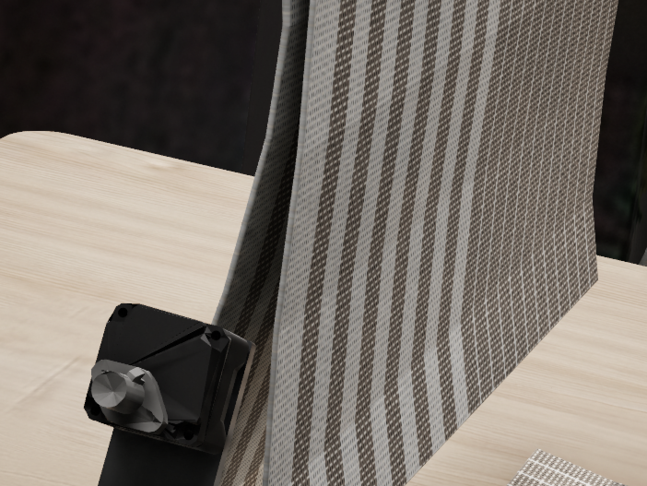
The camera depth at the spot at (57, 58) is 2.43 meters.
The camera depth at the spot at (77, 14) is 2.41 meters.
The camera depth at the spot at (166, 149) is 2.42 meters.
